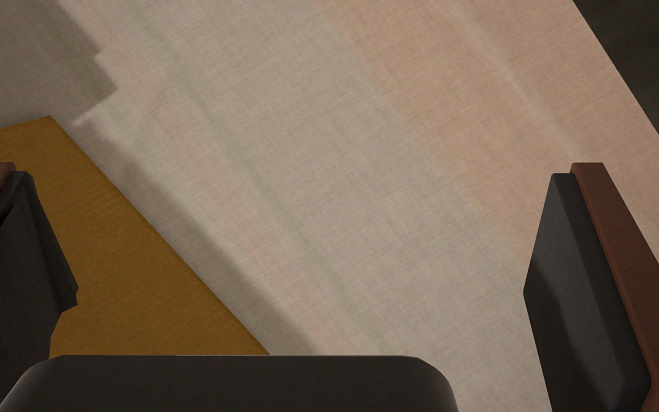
Operator: Estimate how far from the lens the spot at <187, 264> is. [centimeters] Just the number.
Robot: 44.4
Operator: So how far away from us is the spot at <88, 269> in this picture in centimeters? Just the number.
Robot: 40.7
Operator: So how far away from us is the spot at <137, 259> in this picture in centimeters? Just the number.
Robot: 42.7
Operator: What's the length of the vector from the spot at <187, 264> to the spot at <646, 320> in centimeters? Just the number.
Robot: 37.6
Operator: what depth is the spot at <3, 214> at
[centimeters] Just the number.
Robot: 10.1
